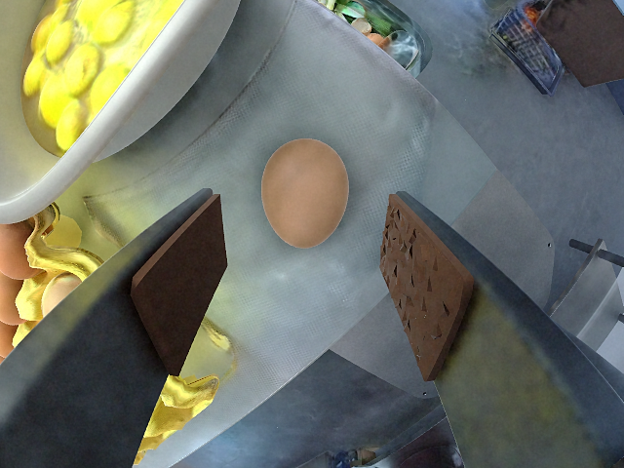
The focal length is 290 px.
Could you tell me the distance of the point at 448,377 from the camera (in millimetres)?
45

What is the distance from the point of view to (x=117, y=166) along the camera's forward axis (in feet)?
0.512

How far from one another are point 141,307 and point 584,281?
4.501 feet

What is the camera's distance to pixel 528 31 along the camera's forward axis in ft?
2.362

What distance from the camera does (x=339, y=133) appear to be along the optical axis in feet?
0.494

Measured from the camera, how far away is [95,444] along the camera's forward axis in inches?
0.92

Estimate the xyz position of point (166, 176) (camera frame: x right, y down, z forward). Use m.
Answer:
(-0.088, -0.035, 0.157)

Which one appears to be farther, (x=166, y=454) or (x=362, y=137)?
(x=166, y=454)

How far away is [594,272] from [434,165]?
1.284 m

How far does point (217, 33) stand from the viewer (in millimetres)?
110

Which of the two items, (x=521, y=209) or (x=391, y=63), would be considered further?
(x=521, y=209)

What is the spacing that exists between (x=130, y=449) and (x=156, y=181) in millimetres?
158

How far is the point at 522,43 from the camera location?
2.411 ft

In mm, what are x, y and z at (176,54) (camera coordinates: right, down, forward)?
(-39, -53, 66)

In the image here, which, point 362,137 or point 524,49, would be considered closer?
point 362,137

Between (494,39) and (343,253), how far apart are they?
118.1 centimetres

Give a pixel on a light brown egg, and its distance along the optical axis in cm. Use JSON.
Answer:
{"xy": [306, 180], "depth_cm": 11.6}

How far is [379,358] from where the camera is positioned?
2.142ft

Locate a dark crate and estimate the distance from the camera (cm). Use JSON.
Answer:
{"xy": [519, 61], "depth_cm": 77.0}
